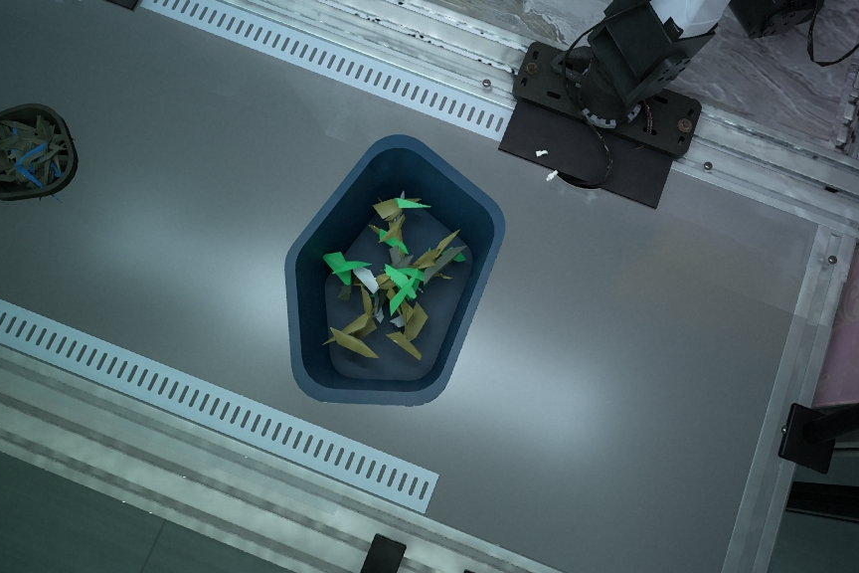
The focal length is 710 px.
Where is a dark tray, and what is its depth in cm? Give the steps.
Position in the image: (29, 165)
Edge pixels: (23, 199), (26, 103)
Span in the image = sqrt((26 - 23)^2 + (199 - 103)^2) = 96 px
True span: about 10.2 cm
Distance from the camera = focal length * true span / span in the image = 710 * 10.2 / 96 = 75.4 cm
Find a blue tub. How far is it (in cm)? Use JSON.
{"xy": [374, 241], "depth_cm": 73.5}
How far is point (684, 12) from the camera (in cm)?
60.9
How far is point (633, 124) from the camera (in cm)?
76.7
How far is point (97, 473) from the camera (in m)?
0.688
